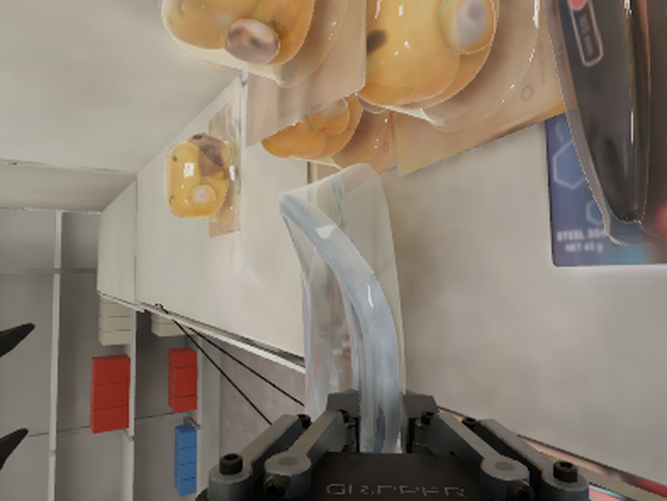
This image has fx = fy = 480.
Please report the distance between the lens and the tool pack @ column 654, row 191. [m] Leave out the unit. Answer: 0.15
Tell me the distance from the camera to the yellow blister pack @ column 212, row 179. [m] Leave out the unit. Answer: 0.56
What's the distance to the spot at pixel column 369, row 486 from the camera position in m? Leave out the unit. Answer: 0.12
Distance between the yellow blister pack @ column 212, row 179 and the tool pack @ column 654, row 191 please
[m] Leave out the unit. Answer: 0.48
